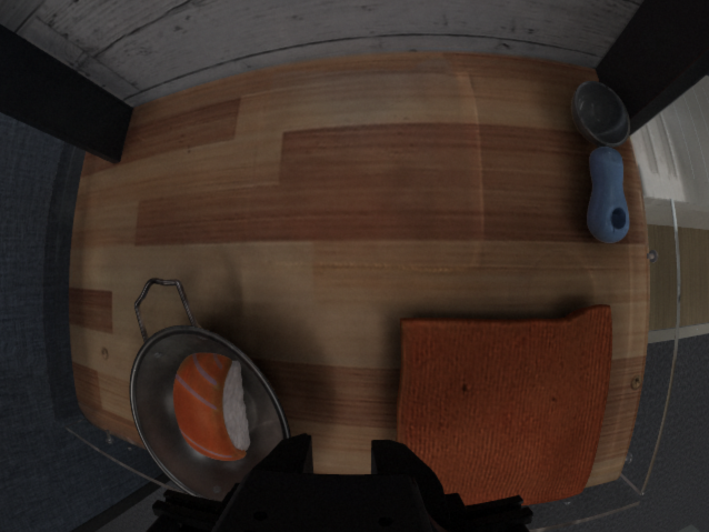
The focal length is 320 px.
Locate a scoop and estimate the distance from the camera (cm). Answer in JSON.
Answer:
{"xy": [589, 103], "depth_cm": 12.6}

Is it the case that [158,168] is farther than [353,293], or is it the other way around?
[158,168]

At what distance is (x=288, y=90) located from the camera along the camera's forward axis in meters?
0.161

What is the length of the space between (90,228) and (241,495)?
243 mm

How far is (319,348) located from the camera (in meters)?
0.148

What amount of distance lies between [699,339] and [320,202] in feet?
3.905

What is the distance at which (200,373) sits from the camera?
0.127 metres

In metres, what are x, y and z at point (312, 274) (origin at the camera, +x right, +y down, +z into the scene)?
(-0.020, 0.004, 0.151)

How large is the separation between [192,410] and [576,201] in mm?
207

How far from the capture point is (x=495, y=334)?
0.125 metres

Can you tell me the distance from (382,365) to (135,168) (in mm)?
202

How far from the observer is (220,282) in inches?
6.26

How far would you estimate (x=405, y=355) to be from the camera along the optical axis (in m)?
0.129

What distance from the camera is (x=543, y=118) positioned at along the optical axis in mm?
136

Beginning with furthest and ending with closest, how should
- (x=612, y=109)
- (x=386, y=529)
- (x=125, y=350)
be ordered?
(x=125, y=350) → (x=612, y=109) → (x=386, y=529)

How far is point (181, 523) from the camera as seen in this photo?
57 millimetres

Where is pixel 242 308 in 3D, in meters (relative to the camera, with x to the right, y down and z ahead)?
(-0.057, 0.021, 0.156)
